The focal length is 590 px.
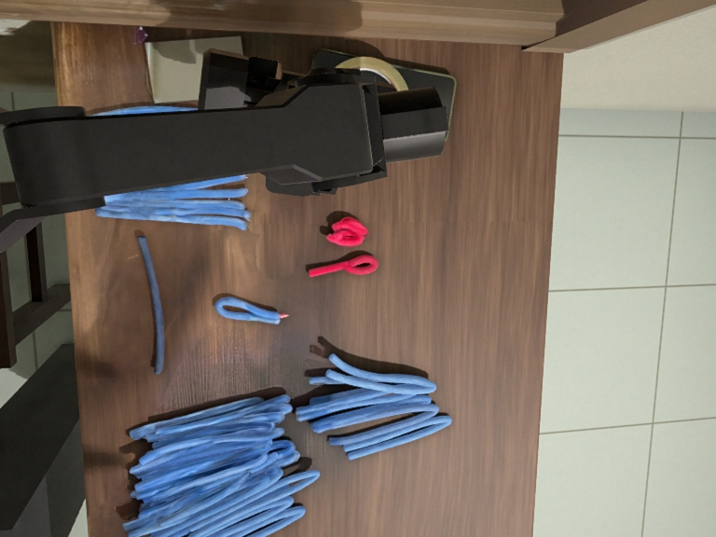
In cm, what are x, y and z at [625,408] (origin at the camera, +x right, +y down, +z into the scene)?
(76.9, 40.4, 170.7)

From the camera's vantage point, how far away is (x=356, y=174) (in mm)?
403

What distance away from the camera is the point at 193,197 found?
637 mm

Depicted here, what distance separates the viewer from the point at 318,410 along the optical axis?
69.5 cm

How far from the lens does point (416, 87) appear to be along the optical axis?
2.177 ft

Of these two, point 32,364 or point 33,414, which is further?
point 32,364

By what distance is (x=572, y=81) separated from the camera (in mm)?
1051

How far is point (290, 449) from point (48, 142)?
1.693 feet

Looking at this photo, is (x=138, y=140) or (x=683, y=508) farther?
(x=683, y=508)

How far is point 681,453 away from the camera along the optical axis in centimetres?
177.4

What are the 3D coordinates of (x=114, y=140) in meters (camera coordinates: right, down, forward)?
(-0.120, -0.063, 0.292)

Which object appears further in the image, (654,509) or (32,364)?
(654,509)

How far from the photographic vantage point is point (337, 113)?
0.388 metres

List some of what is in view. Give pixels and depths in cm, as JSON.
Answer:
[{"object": "dark blue cord", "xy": [155, 292], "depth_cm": 64.5}]

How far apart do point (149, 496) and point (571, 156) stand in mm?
1300

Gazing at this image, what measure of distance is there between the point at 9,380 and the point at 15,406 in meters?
0.402

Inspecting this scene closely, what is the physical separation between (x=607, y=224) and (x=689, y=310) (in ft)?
1.247

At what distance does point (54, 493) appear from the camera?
0.822 metres
